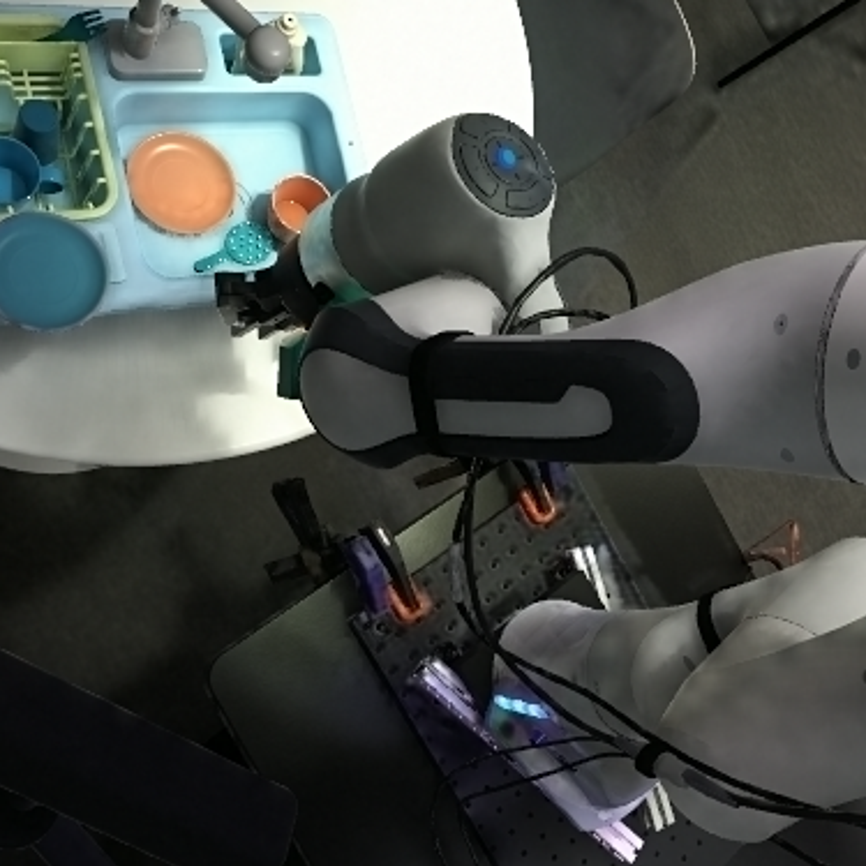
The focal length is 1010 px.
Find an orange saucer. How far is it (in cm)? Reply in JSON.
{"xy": [185, 174], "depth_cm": 93.6}
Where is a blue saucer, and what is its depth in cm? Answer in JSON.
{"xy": [19, 257], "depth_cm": 80.0}
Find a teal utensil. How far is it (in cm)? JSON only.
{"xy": [250, 245], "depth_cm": 94.7}
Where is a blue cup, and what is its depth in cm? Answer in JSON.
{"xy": [19, 176], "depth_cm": 86.6}
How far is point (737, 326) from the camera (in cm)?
44.2
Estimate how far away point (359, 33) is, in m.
1.091
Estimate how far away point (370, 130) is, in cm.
107.7
